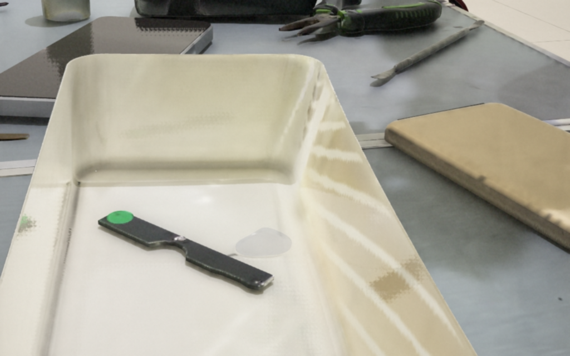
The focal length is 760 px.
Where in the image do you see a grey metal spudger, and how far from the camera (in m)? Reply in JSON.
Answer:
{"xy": [448, 41], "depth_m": 0.473}

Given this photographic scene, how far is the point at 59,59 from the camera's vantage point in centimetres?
38.3

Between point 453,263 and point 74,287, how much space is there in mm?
118

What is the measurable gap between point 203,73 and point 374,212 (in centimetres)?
11.2

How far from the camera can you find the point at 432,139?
1.035 ft

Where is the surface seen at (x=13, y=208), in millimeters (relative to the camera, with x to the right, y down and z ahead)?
(-96, 11, 266)

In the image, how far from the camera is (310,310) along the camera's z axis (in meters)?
0.21

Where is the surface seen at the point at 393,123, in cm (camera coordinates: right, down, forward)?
(4.7, -2.4, 33.2)

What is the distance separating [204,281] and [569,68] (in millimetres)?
307

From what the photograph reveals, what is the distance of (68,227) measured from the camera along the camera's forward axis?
245 millimetres

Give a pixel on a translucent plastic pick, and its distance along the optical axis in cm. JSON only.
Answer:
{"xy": [261, 242], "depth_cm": 24.0}

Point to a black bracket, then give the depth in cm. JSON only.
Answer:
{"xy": [123, 222], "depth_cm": 24.5}

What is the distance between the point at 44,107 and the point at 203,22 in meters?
0.15

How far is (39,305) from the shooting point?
190mm

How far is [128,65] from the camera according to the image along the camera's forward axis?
26.9cm

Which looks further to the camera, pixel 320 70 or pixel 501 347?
pixel 320 70

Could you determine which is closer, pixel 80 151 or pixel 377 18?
pixel 80 151

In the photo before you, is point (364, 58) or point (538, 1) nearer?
point (364, 58)

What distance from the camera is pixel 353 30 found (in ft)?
1.60

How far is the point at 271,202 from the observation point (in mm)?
267
